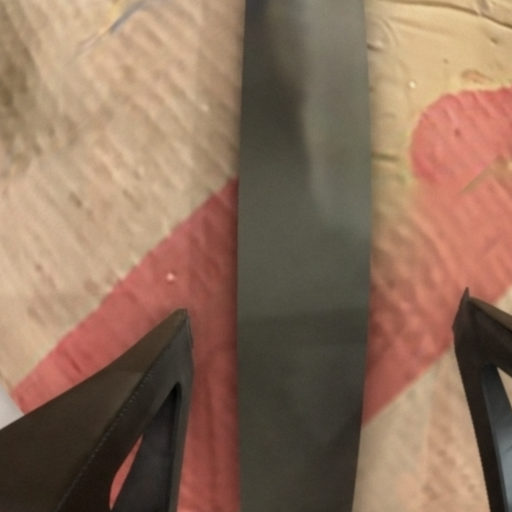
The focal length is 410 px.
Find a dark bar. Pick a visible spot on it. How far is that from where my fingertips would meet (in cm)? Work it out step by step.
Where the fingertips would meet: at (330, 323), depth ≈ 10.1 cm
Dark bar: at (320, 149), depth ≈ 10.1 cm
Ahead = object depth − fingertip depth = 10.1 − 10.1 = 0.0 cm
Right of the fingertips ≈ -0.3 cm
Down from the fingertips ≈ -4.5 cm
Straight-line distance = √(ahead² + right² + down²) = √(0.0² + (-0.3)² + (-4.5)²) = 4.5 cm
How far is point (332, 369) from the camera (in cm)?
10.2
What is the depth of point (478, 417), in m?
0.085
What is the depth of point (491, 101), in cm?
11.7
